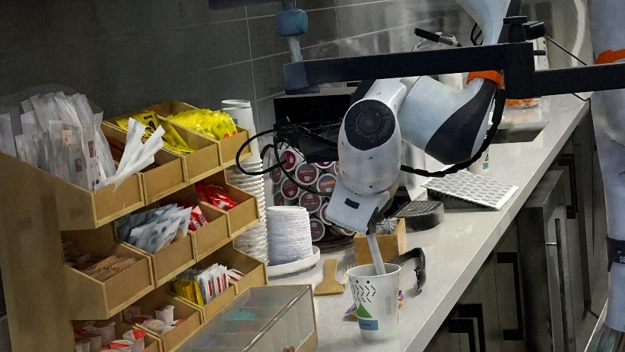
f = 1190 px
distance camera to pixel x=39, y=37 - 2.04 m.
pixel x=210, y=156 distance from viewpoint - 2.09 m.
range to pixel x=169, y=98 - 2.53 m.
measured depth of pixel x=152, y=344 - 1.83 m.
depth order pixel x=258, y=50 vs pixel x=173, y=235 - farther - Pixel x=258, y=50.
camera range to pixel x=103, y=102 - 2.25 m.
